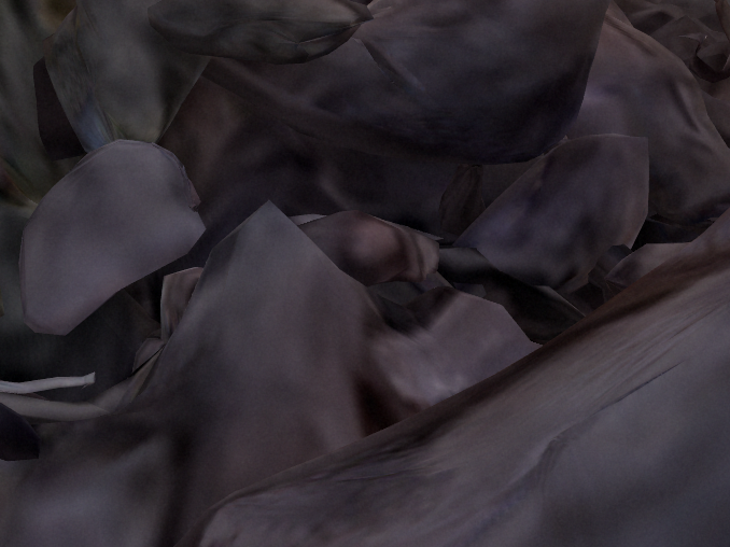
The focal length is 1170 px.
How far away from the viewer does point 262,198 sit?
272 millimetres

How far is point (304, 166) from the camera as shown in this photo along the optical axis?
273 millimetres

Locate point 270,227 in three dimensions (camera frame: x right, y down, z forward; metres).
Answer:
(-0.013, -0.006, 0.166)

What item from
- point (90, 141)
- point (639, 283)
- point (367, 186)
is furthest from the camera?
point (367, 186)

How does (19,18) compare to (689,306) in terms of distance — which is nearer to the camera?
(689,306)

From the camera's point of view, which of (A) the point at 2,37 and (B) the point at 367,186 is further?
(B) the point at 367,186

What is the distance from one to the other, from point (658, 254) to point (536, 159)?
66 mm

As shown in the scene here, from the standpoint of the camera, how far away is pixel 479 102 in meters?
0.253

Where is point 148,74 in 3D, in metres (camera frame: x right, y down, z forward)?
(-0.039, -0.036, 0.211)

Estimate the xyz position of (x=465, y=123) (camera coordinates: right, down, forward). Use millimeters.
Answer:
(22, -33, 259)

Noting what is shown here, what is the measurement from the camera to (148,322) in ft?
0.796

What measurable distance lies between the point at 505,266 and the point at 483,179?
0.110 ft

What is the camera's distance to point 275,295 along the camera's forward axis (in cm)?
16.7

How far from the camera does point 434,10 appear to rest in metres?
0.252

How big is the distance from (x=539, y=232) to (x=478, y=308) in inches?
2.20

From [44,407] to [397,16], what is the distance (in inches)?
4.52

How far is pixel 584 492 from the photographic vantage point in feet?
0.328

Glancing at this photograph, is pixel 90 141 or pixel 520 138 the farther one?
pixel 520 138

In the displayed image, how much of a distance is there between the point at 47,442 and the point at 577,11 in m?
0.160

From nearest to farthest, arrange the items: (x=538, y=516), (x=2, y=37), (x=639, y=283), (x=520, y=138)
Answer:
(x=538, y=516) < (x=639, y=283) < (x=2, y=37) < (x=520, y=138)

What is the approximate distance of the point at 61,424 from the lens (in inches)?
6.89

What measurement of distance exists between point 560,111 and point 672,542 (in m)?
0.186

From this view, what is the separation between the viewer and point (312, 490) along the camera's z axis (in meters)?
0.112
